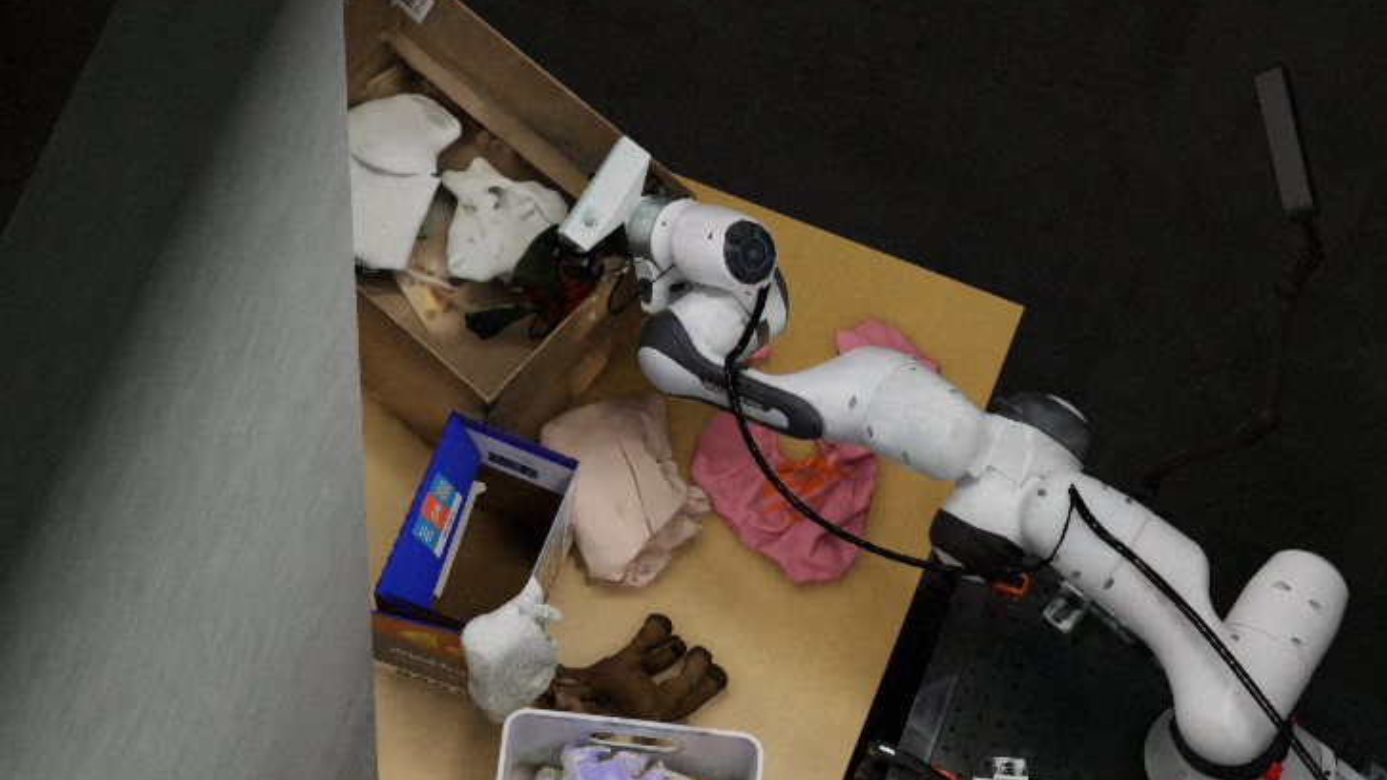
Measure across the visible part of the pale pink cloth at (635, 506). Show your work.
Real size ≈ 22.3 cm
Edges: (593, 402), (661, 571)
Apparent size = √((661 − 593)² + (571 − 402)²) = 182 px
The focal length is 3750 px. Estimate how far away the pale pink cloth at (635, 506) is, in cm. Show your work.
Depth = focal length × real size / apparent size = 3750 × 22.3 / 182 = 459.5 cm
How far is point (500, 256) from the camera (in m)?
4.457
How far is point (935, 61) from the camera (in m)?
5.578
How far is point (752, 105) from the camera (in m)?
5.513
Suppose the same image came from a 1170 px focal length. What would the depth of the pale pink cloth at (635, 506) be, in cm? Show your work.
Depth = focal length × real size / apparent size = 1170 × 22.3 / 182 = 143.4 cm
